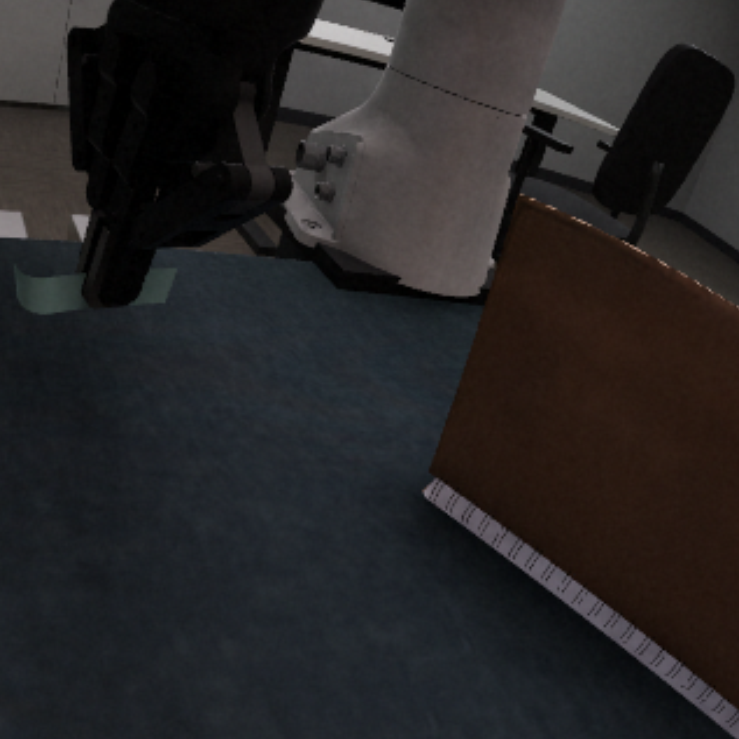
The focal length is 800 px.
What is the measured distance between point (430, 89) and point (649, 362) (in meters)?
0.322

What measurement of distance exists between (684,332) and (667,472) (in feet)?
0.187

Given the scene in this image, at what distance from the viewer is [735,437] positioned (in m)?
0.263

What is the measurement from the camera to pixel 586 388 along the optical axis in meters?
0.296

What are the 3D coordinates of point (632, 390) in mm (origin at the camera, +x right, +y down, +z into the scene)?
(97, 6, 283)

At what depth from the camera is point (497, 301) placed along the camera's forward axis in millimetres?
305

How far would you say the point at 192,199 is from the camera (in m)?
0.239

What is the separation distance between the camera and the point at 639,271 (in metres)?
0.261

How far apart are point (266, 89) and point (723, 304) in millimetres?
159

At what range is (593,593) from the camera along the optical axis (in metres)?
0.337

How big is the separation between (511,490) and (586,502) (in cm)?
3.7

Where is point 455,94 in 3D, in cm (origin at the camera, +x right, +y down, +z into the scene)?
(6.6, -19.0, 53.6)

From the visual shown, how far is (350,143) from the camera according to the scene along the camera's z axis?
579mm

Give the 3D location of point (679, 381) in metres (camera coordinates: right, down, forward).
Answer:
(0.110, 0.002, 0.269)

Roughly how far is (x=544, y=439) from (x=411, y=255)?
27.6 centimetres

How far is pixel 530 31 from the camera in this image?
0.511 meters

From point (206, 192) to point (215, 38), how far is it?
4.8cm

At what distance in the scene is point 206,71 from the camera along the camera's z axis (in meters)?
0.228
